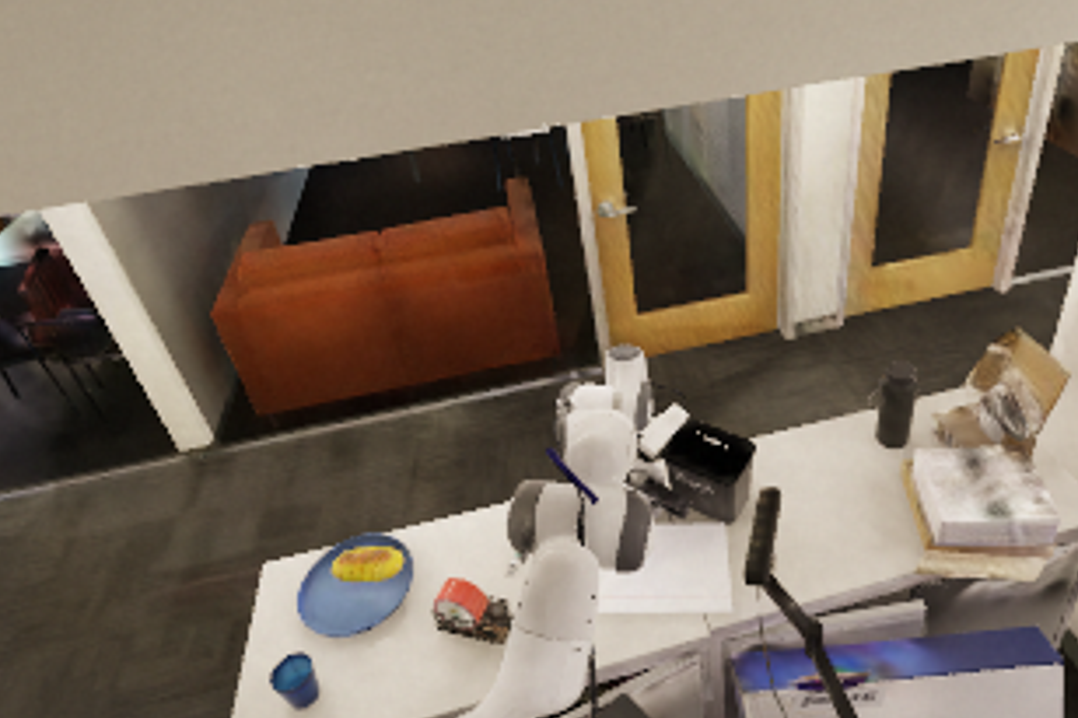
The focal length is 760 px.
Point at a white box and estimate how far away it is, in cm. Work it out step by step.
Position in the image: (950, 492)
Endpoints: (985, 449), (985, 546)
Span in pixels = 546 − 449 = 97 px
Physical span ≈ 21.0 cm
Distance = focal length × physical span ÷ span in pixels = 760 × 21.0 ÷ 97 = 164.5 cm
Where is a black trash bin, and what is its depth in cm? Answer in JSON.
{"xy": [712, 502], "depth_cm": 169.4}
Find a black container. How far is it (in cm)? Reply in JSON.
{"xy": [705, 457], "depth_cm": 167.8}
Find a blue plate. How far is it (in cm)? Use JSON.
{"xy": [372, 604], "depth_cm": 161.5}
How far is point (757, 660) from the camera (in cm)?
148.7
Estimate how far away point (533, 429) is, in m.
3.514
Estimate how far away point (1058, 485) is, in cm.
173.9
